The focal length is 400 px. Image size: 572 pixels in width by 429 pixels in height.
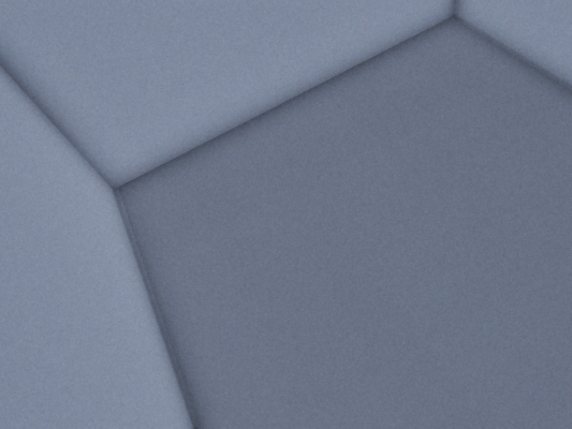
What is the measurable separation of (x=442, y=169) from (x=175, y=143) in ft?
0.664

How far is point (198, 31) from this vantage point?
0.858ft

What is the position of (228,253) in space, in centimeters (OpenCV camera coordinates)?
(-3.9, 2.7, 27.0)

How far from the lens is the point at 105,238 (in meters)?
0.239

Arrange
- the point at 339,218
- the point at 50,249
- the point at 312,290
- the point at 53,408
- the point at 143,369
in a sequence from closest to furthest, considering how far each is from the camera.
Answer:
the point at 53,408
the point at 50,249
the point at 143,369
the point at 312,290
the point at 339,218

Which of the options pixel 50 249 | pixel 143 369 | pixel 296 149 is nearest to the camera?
pixel 50 249

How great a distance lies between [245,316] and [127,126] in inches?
6.33

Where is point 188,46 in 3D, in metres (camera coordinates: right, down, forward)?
(-0.065, -0.112, 0.266)

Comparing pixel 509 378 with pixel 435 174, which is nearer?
pixel 509 378

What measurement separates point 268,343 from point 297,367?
2.2 cm

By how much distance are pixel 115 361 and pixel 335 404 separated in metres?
0.113

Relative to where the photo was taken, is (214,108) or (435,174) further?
(214,108)

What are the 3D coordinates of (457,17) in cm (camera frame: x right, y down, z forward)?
(15.4, -17.7, 36.0)

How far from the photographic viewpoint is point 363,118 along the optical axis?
1.035 feet

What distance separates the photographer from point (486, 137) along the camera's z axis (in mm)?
285

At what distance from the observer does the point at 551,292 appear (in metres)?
0.222

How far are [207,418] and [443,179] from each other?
0.210m

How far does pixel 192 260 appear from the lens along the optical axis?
0.893ft

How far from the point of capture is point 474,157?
10.95 inches

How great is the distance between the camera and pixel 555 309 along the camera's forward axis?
21.7cm

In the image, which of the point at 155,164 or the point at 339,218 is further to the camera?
the point at 155,164

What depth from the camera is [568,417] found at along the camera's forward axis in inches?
7.50

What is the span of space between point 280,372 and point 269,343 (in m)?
0.017
